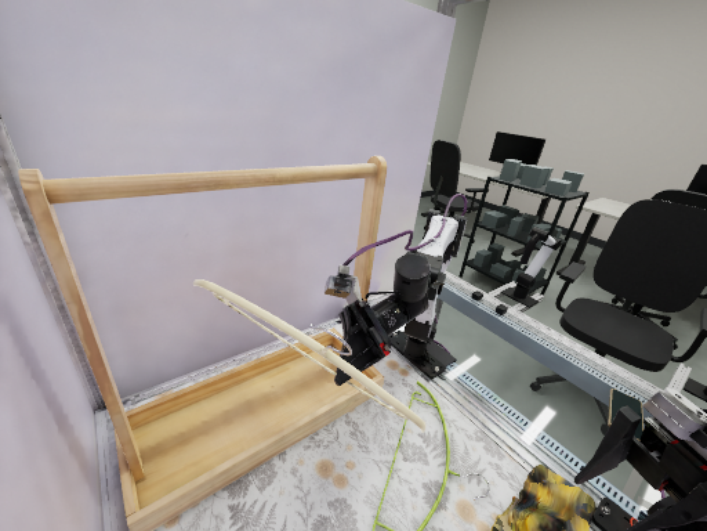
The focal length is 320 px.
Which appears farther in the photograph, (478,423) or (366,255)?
(478,423)

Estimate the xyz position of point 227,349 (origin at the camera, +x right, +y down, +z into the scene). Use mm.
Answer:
(-376, 249, 957)

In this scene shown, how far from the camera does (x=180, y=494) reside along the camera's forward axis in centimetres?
56.4

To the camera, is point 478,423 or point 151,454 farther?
point 478,423

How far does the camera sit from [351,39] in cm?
78.0

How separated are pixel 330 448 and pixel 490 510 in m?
0.341

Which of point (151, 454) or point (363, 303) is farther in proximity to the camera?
point (151, 454)

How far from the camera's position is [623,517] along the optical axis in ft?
2.083

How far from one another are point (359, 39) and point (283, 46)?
0.683 feet

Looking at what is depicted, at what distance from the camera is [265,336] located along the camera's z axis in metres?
1.028

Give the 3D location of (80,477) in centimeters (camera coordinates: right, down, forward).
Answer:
(-44.6, 34.7, 52.6)

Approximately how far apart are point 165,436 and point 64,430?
0.742ft

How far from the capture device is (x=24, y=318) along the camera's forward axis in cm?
46.1

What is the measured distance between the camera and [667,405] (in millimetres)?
343

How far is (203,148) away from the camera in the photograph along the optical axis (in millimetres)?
690

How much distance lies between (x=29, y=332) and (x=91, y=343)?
4.09 inches

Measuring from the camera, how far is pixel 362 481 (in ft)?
2.169
